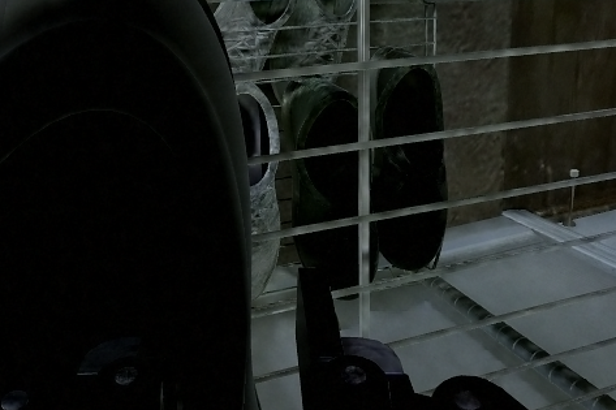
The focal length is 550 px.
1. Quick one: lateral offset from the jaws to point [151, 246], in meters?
0.025 m left
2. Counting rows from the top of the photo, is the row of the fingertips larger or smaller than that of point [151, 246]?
Larger
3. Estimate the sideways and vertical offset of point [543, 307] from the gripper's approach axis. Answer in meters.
0.138 m right, 0.065 m down
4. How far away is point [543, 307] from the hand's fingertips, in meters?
0.180 m
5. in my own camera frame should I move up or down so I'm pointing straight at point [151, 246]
Up
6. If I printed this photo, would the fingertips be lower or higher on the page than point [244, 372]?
Higher
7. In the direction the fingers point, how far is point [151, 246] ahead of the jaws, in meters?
0.009 m
